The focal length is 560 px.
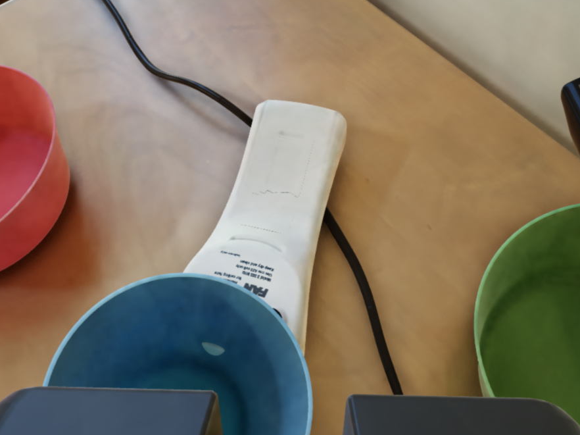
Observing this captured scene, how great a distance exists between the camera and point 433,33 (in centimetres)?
36.6

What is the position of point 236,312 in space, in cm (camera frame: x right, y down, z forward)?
(-1.9, 3.3, 19.5)

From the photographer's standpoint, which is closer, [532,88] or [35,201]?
[35,201]

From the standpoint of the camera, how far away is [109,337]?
0.631 ft

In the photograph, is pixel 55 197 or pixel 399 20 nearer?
pixel 55 197

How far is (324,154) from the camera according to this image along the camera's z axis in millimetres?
271

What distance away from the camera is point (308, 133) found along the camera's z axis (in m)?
0.28

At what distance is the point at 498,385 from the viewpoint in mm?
238

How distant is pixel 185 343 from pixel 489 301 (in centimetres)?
12.7

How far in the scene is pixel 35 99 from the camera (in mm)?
296

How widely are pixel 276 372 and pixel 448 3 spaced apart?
25.3 centimetres

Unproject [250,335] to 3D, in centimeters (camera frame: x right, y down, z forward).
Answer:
(-1.4, 4.3, 20.3)

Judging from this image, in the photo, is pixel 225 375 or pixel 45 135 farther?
pixel 45 135

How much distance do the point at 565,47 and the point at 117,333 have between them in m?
0.26

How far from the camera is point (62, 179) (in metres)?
0.29

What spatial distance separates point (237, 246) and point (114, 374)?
7.2cm

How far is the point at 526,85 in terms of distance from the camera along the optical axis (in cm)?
32.7
